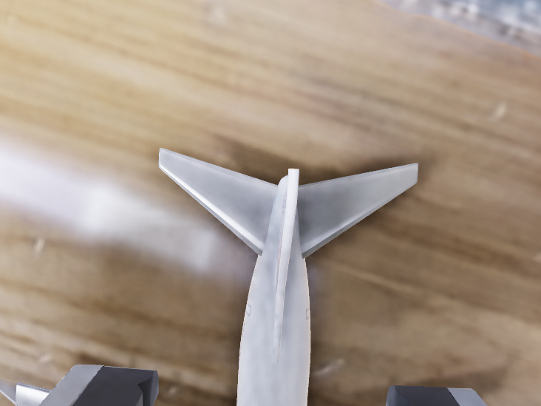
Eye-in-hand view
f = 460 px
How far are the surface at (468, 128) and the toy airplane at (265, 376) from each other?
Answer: Approximately 77 mm.
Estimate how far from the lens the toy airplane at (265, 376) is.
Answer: The camera is 100 mm from the toy airplane at (265, 376).
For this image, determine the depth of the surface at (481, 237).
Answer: Depth: 120 mm.
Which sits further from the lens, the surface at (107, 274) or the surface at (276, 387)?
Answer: The surface at (107, 274), it's more distant.
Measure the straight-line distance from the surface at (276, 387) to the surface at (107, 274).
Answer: roughly 54 mm
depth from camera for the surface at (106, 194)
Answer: Roughly 119 mm.
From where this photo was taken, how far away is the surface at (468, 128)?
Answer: Around 116 mm.
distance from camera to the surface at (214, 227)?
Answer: Its depth is about 120 mm.
